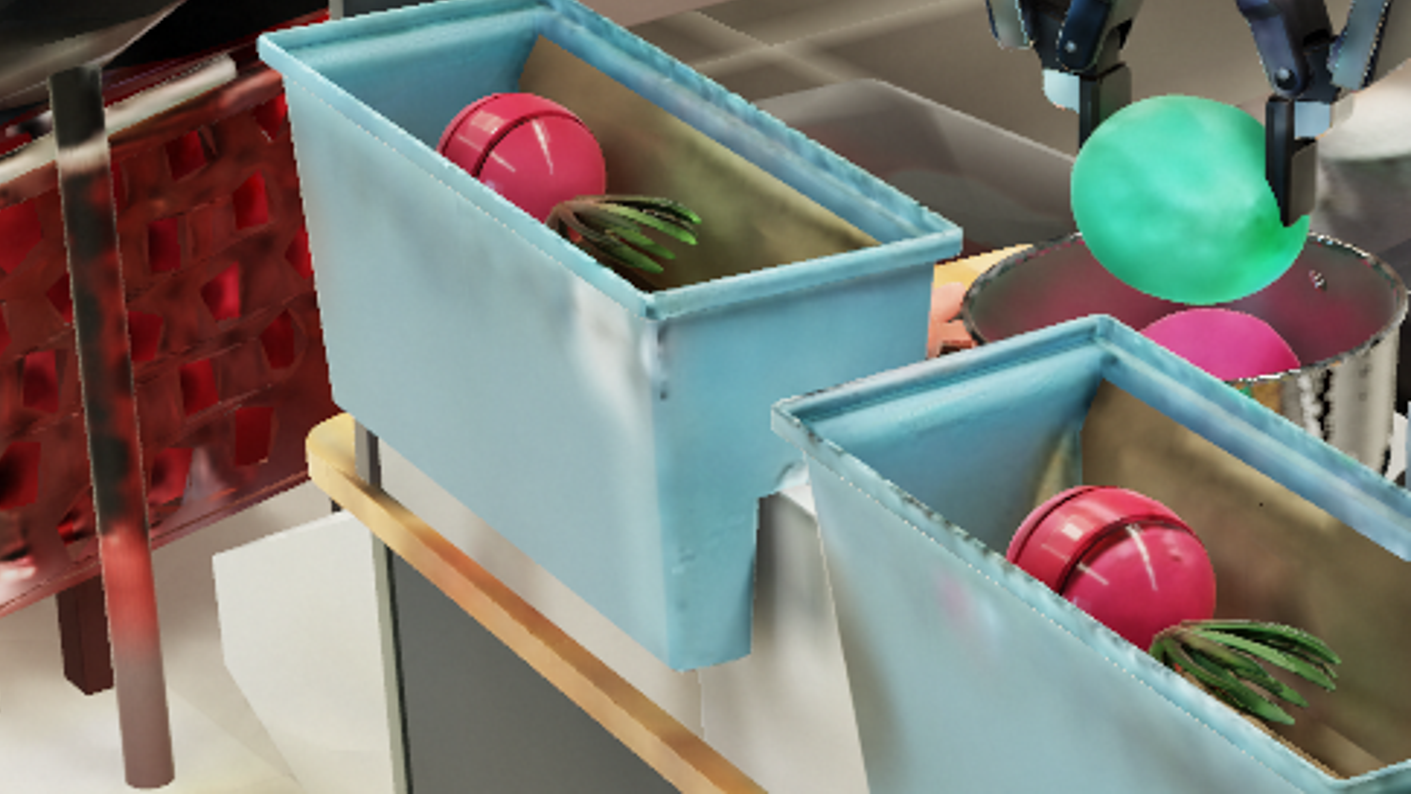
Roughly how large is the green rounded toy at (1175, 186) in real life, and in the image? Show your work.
Actual span ≈ 6.1 cm
Opposite edges: (1134, 102), (1230, 299)
Span in pixels = √((1230 − 1134)² + (299 − 102)²) = 219 px
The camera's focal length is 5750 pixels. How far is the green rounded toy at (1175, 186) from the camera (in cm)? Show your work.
Depth = focal length × actual span / span in pixels = 5750 × 6.1 / 219 = 160.2 cm
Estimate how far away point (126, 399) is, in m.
2.894
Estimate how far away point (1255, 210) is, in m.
1.600
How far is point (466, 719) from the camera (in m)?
1.834
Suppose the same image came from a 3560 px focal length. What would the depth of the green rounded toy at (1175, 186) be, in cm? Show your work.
Depth = focal length × actual span / span in pixels = 3560 × 6.1 / 219 = 99.2 cm
